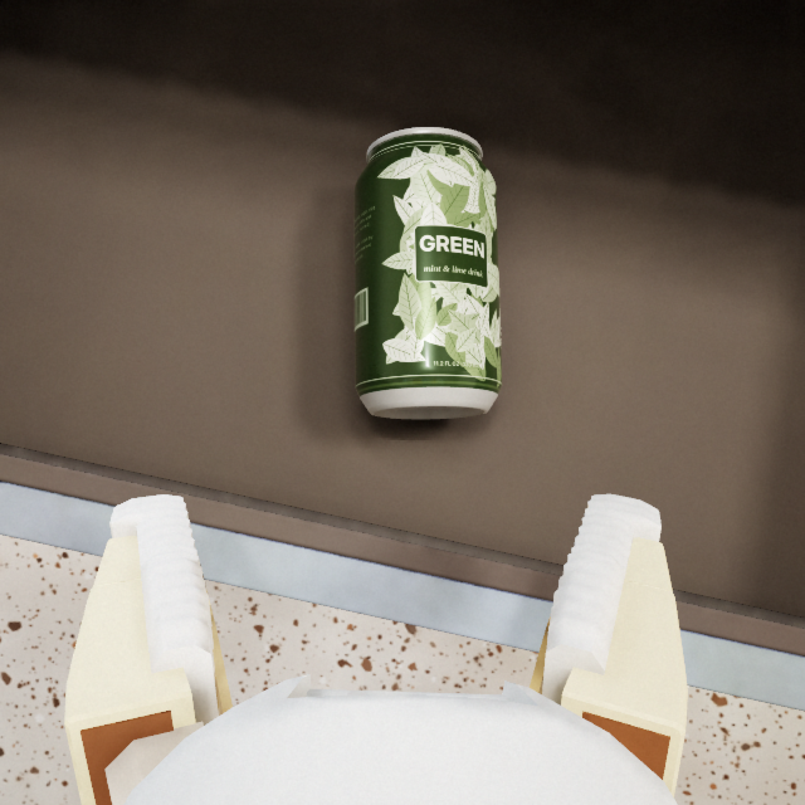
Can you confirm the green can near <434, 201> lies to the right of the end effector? Yes.
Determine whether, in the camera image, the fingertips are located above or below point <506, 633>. Above.
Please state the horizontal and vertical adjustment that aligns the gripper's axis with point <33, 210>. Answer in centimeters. Left 18.4 cm; up 5.3 cm.
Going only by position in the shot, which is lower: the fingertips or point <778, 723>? Point <778, 723>.
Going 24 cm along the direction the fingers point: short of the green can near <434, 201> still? No.
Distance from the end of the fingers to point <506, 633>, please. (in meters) 0.079 m.
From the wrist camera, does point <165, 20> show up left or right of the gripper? Left.
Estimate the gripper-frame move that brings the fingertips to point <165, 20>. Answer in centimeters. Left 12.1 cm; up 14.4 cm; forward 25.6 cm.
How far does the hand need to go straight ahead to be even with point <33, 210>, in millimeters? 203 mm.
